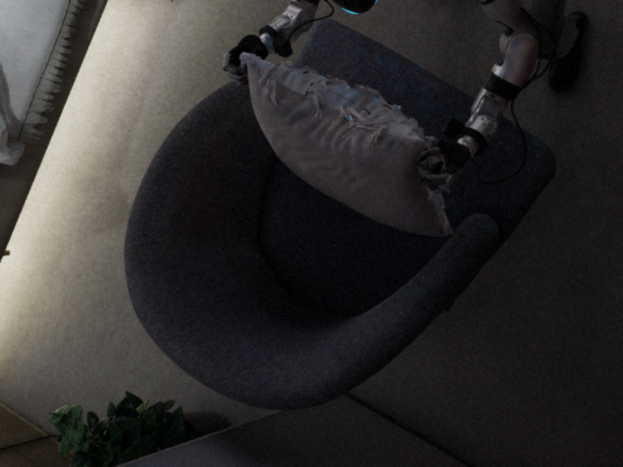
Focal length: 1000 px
Operator: Could you estimate how far the fringed cushion at (367, 147) is from the camera?
A) 6.1 feet
B) 12.4 feet
C) 3.0 feet
Robot: A
Operator: the depth at pixel (351, 446)?
A) 2.2 feet
B) 7.6 feet
C) 1.2 feet
D) 4.1 feet
Robot: B
Operator: Measure how far the fringed cushion at (367, 147) and pixel (616, 14) are from each other.
A) 3.3 feet
B) 5.1 feet
Robot: A
Operator: Could you work out the distance between pixel (612, 432) and pixel (598, 16)?
A) 13.0 feet
B) 6.7 feet
C) 3.4 feet
D) 25.3 feet
Robot: C
Operator: If you stretched a string from pixel (351, 446) straight to pixel (555, 254), how long would it be?
A) 1.5 feet
B) 2.4 feet
Robot: B
